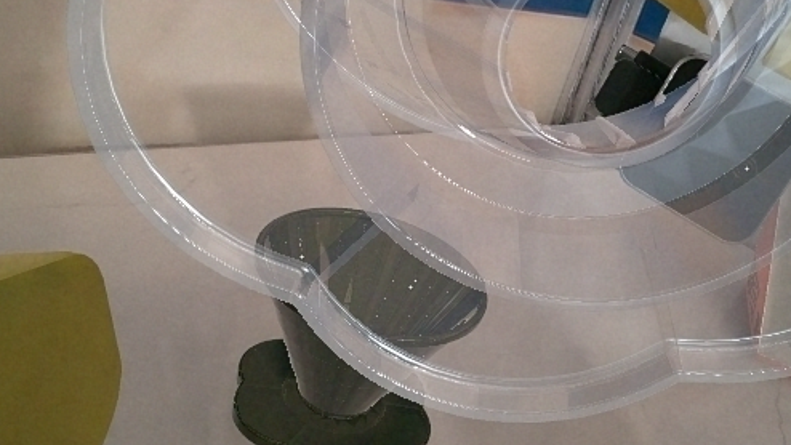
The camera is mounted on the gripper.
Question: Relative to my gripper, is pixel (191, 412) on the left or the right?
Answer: left

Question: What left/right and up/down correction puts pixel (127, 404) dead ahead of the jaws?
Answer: 16.0 cm left, then 21.1 cm down

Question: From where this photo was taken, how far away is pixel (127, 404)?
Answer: 37.0 cm

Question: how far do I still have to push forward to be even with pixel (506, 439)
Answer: 27.3 cm

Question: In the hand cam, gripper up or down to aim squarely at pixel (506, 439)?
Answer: down

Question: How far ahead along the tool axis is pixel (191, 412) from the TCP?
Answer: 23.9 cm

